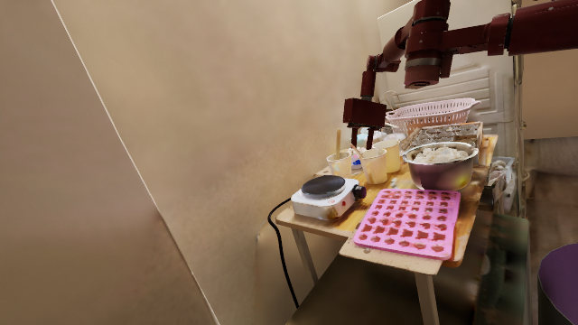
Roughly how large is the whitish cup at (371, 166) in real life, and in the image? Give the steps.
Physical size ≈ 11.2 cm
Edges: (371, 149), (373, 184)
Apparent size = √((373 − 371)² + (184 − 149)²) = 35 px
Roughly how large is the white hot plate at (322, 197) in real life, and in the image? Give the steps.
Physical size ≈ 19.5 cm
Edges: (291, 197), (365, 197)
Apparent size = 365 − 291 = 74 px
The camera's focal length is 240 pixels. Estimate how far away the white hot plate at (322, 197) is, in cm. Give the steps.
Depth = focal length × physical size ÷ apparent size = 240 × 19.5 ÷ 74 = 63.2 cm
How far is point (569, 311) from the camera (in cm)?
70.4
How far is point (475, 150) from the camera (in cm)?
53.6
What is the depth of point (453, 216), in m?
0.457
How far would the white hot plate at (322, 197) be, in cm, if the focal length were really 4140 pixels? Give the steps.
Depth = focal length × physical size ÷ apparent size = 4140 × 19.5 ÷ 74 = 1090.9 cm
